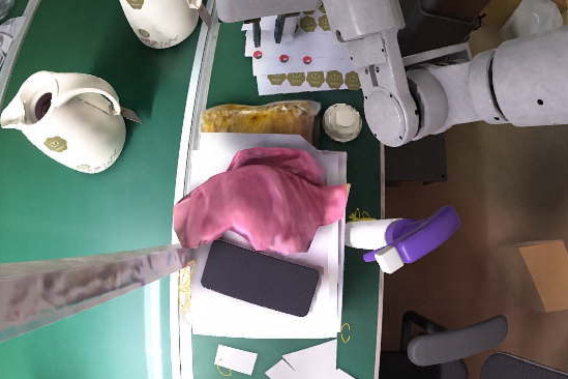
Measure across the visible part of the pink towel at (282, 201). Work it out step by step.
True size ≈ 21.9 cm
Opposite edges: (187, 194), (345, 206)
Size in the image = √((345 − 187)² + (206 − 194)²) = 158 px
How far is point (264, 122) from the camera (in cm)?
53.4
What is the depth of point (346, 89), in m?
0.628
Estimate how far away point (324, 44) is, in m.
0.642
